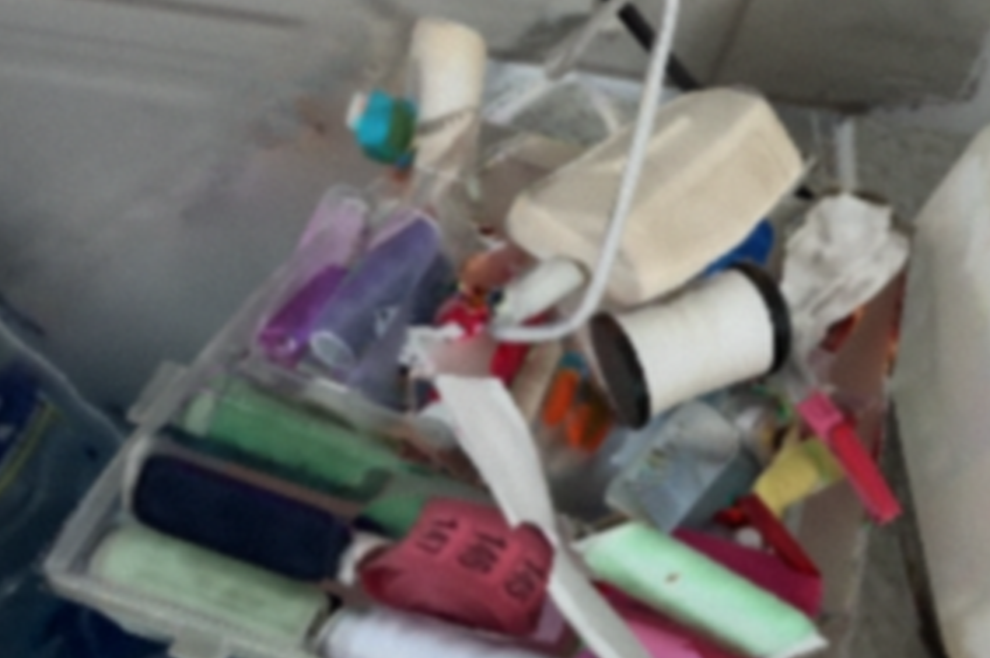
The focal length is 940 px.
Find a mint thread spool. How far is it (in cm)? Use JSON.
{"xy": [634, 544], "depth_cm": 20.0}
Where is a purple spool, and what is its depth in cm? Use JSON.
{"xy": [390, 285], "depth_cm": 22.5}
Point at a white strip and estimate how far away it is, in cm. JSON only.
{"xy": [477, 432], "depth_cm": 20.5}
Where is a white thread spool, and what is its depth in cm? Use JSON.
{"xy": [418, 652], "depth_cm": 19.6}
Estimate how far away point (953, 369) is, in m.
0.27
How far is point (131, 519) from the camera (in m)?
0.21
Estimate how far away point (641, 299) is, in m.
0.22
